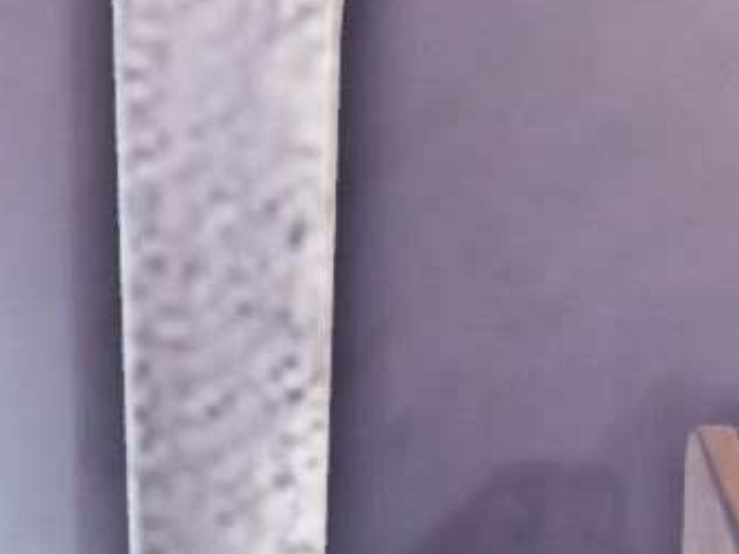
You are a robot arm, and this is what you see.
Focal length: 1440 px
- the point at (277, 99) depth value: 7.7 cm
- camera depth of the point at (11, 286): 9.0 cm
- estimated depth of the point at (134, 55): 7.7 cm
